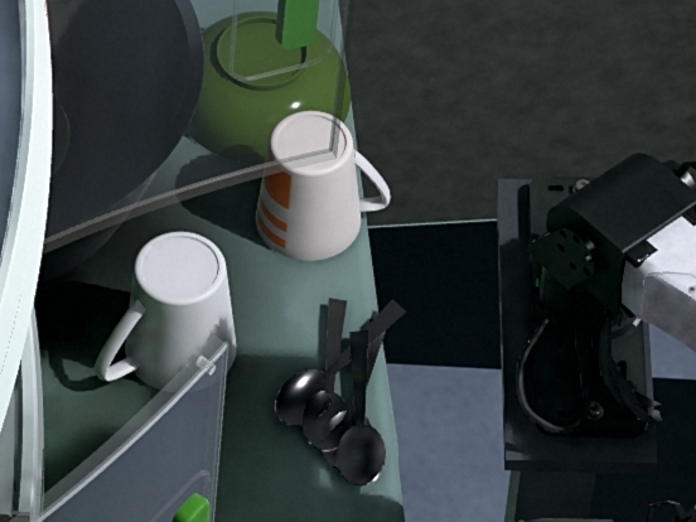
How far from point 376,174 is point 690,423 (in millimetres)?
1041

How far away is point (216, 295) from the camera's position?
247.7cm

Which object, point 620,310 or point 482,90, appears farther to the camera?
point 482,90

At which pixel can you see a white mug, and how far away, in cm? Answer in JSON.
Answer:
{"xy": [163, 337], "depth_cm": 249.3}

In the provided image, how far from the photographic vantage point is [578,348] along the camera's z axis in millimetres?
2180

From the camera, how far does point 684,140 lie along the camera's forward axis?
11.936 ft

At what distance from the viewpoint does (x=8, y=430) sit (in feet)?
7.345

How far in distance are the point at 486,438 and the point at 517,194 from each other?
1281 mm

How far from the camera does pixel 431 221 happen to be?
3.706 meters

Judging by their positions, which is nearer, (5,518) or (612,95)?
(5,518)

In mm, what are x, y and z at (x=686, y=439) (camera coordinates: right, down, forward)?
(347, 183, 3548)

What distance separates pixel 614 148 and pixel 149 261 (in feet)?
4.038

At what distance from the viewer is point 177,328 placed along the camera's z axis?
2.484 m

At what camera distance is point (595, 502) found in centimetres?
349.8

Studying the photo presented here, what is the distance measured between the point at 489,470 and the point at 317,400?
1.009 m

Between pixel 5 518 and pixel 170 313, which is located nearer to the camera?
pixel 5 518

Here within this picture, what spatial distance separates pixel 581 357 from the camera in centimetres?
217.3

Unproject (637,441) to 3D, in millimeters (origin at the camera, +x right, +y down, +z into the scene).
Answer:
(181, 113, 2164)

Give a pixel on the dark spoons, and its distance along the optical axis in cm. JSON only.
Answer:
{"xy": [347, 454], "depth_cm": 249.9}
